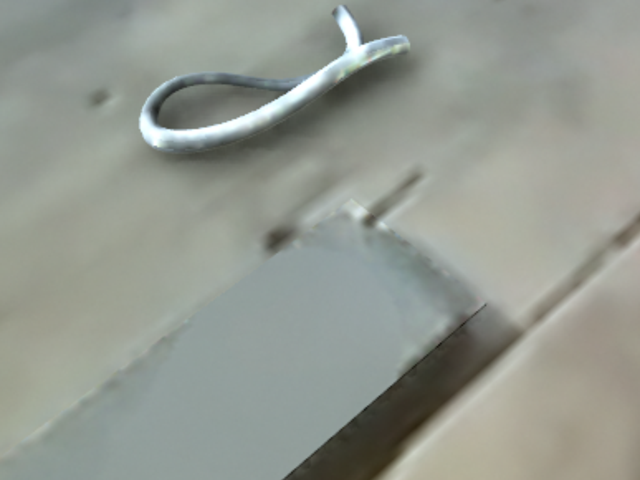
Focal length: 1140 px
Query: What depth would a depth sensor at the camera report for pixel (x=291, y=396)?
Result: 20.9 centimeters from the camera.
Query: I need to know if pixel (x=220, y=73) is closer than 10 centimeters to the camera. Return a boolean.
Result: false
Query: What's the distance from my viewpoint to pixel (x=225, y=434)?
Result: It's roughly 20.4 centimeters from the lens.
